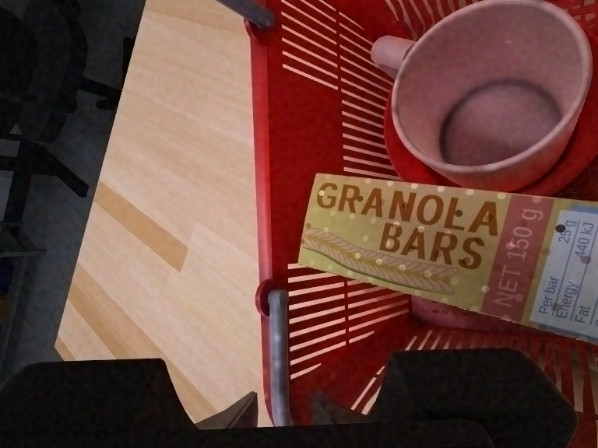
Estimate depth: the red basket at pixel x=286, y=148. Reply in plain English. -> It's roughly 18.9 centimetres from the lens.
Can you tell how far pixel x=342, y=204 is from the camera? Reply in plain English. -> It's 12.7 centimetres away.
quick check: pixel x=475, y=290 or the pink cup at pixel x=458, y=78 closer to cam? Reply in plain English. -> Pixel x=475, y=290 is closer to the camera.
